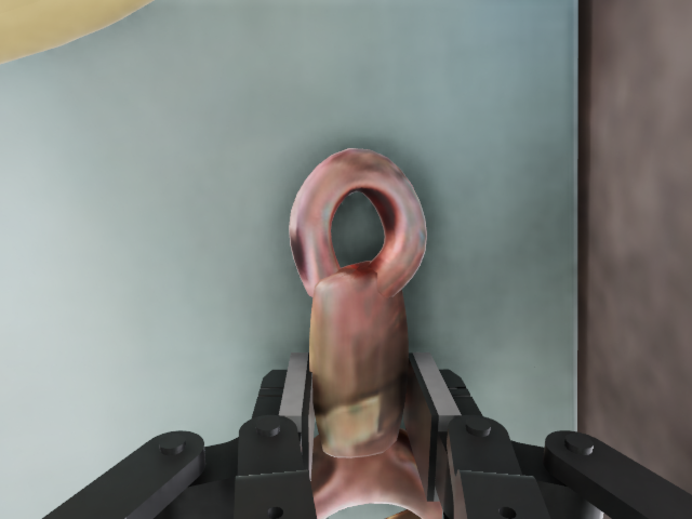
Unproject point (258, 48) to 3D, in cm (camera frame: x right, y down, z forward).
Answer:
(-2.2, -5.3, 12.8)

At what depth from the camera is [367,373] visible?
135 mm

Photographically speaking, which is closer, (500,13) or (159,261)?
(500,13)

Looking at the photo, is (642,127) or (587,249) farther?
(587,249)

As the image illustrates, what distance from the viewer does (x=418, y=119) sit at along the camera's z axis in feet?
0.443

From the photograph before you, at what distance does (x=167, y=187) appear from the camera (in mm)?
140

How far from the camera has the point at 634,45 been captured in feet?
0.369

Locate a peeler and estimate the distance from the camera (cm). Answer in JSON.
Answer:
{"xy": [374, 323], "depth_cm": 13.3}

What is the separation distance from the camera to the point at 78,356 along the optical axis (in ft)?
0.517

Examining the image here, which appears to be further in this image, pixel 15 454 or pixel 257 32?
pixel 15 454

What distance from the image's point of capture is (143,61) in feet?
0.423

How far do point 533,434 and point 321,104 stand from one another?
0.403 ft

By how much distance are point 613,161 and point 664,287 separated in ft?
0.108

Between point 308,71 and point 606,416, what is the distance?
129mm

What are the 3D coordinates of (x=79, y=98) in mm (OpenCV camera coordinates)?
(-69, -42, 132)

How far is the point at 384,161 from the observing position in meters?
0.124

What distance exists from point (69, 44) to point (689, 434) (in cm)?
16.9

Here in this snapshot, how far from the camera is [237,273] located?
0.488 feet
